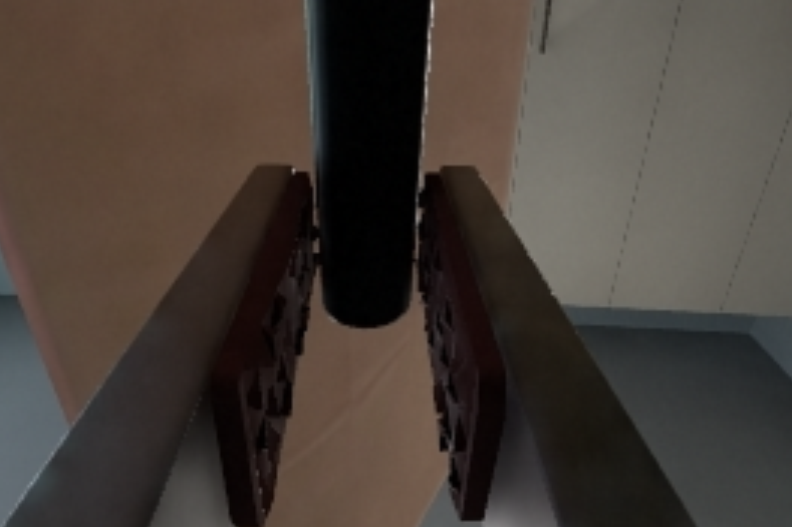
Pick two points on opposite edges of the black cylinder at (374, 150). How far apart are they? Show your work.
Real span ≈ 1.4 cm
Opposite edges: (313, 150), (420, 150)
Span in pixels = 420 − 313 = 107 px
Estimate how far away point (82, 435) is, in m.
0.028
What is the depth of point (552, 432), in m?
0.029
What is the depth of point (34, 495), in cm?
2.4
